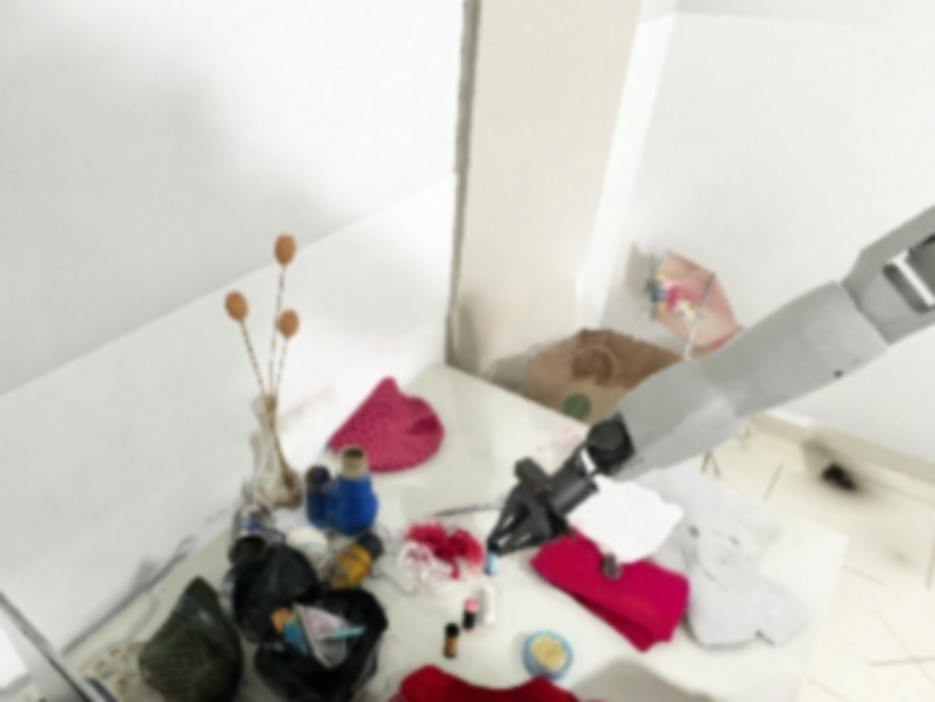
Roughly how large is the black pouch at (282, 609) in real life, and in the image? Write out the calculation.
Actual size ≈ 23.1 cm
Edge pixels: (230, 566), (369, 683)
Size in the image = √((369 - 230)² + (683 - 566)²) = 182 px
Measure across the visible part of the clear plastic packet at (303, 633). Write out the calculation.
Actual size ≈ 8.8 cm
Edge pixels: (275, 625), (345, 646)
Size in the image = √((345 - 275)² + (646 - 625)²) = 73 px
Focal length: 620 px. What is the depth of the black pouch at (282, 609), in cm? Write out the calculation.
Depth = focal length · actual size / size in the image = 620 · 23.1 / 182 = 78.7 cm
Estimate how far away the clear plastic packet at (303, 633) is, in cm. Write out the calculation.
Depth = focal length · actual size / size in the image = 620 · 8.8 / 73 = 74.7 cm
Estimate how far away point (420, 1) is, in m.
0.876
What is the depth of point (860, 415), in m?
2.111
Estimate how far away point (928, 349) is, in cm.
189.4
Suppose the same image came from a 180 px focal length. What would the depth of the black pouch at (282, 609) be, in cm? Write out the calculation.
Depth = focal length · actual size / size in the image = 180 · 23.1 / 182 = 22.8 cm
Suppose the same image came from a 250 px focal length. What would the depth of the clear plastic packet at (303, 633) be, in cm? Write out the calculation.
Depth = focal length · actual size / size in the image = 250 · 8.8 / 73 = 30.1 cm
